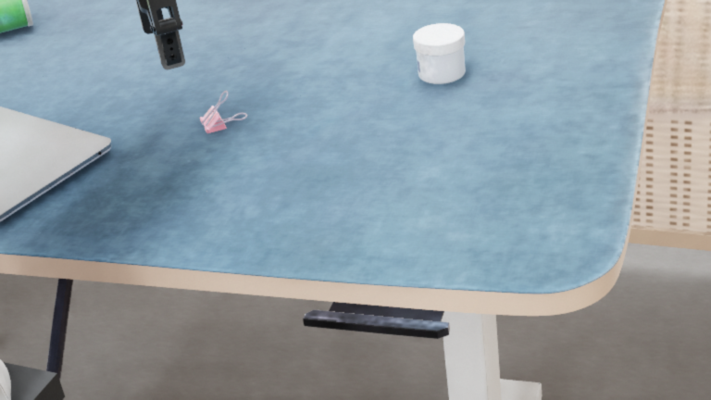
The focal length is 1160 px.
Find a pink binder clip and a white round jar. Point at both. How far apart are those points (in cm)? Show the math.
Pink binder clip: pixel (216, 124), depth ≈ 118.3 cm
White round jar: pixel (445, 73), depth ≈ 119.6 cm
Gap in the image plane ≈ 24.2 cm
Depth gap = 119.6 - 118.3 = 1.3 cm
Total distance = √(gap in the image plane² + depth gap²) = √(24.2² + 1.3²) = 24.2 cm
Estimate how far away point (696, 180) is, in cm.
196.2
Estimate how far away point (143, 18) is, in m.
1.155
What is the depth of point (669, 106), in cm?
190.4
